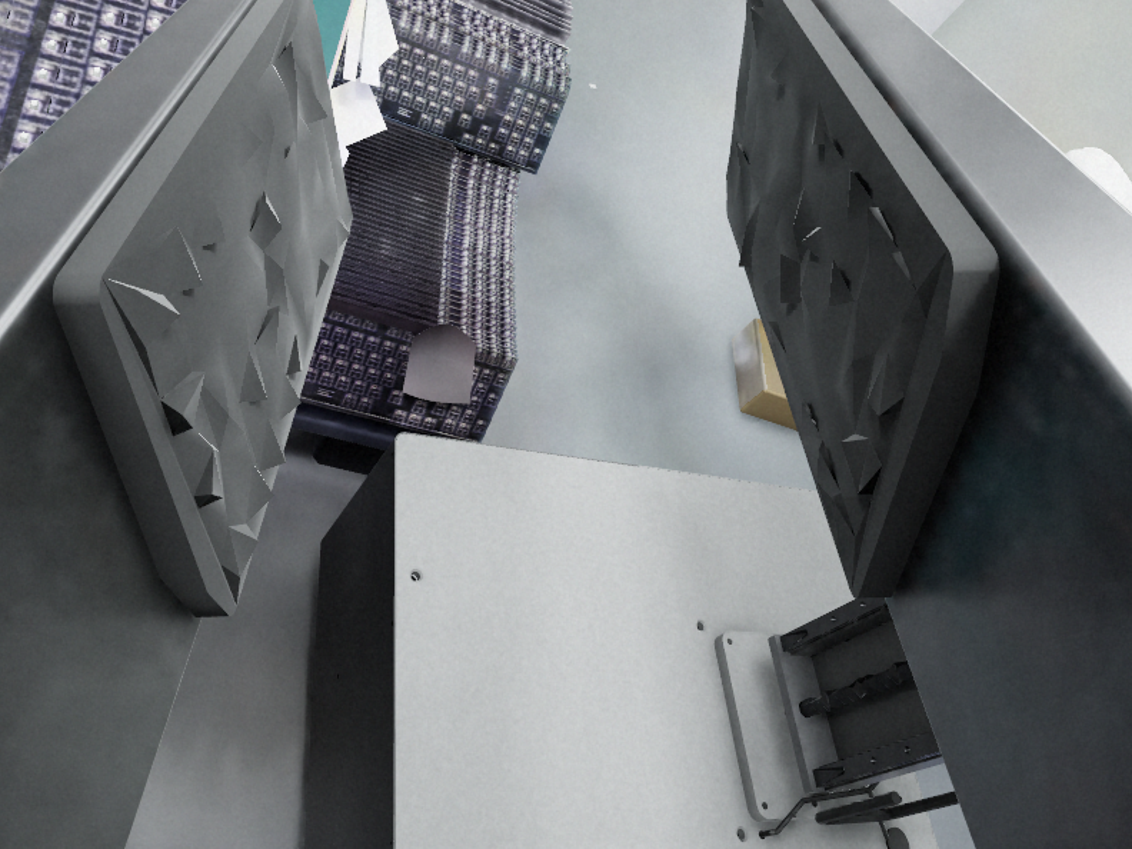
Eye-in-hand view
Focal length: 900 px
The paper slip @ x=436, y=356 is roughly 7.5cm across.
From where the picture was taken, the paper slip @ x=436, y=356 is about 102.9cm away.
